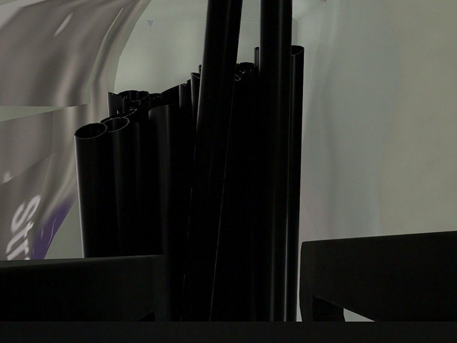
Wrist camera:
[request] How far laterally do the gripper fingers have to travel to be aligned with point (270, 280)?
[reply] right by 11 millimeters
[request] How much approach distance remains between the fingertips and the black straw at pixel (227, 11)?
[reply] 23 millimeters
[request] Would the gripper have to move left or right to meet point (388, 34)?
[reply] right
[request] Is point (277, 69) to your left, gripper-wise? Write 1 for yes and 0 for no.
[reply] 0
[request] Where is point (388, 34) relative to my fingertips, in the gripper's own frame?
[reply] right by 32 millimeters, then up by 51 millimeters, then forward by 6 millimeters
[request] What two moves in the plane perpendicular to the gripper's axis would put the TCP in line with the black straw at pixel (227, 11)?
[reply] left by 1 millimeter, then up by 58 millimeters
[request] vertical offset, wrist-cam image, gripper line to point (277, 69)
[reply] up by 45 millimeters
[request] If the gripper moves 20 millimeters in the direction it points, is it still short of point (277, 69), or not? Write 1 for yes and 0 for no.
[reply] 1
